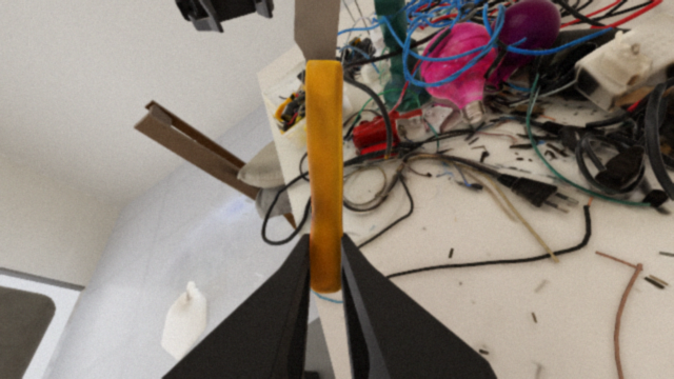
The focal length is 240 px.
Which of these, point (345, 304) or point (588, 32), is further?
point (588, 32)

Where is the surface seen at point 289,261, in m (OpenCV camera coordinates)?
(-0.017, 0.025, 0.082)

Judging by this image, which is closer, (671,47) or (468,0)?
(671,47)

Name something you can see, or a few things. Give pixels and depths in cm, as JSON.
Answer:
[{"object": "knife", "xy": [322, 147], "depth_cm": 9.1}, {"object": "white electrical adapter", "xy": [617, 58], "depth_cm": 20.4}]

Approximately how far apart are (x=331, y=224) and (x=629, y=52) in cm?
29.8

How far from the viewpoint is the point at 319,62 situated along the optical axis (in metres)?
0.08

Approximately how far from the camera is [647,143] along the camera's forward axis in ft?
0.55

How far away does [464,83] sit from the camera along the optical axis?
0.29 meters

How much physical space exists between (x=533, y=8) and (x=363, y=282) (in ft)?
1.27

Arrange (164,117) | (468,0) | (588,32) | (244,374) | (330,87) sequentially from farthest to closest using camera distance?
(164,117) > (468,0) > (588,32) > (330,87) > (244,374)

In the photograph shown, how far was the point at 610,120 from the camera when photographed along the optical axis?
0.22m

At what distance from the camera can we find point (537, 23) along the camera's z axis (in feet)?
0.91

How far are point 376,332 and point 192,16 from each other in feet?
1.03

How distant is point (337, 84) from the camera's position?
0.278 ft

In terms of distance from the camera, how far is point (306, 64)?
8.5cm

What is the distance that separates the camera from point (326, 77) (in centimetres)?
8.3

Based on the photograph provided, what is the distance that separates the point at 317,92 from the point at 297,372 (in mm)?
99

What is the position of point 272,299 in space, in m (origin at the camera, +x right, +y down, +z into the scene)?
(-0.017, 0.029, 0.061)
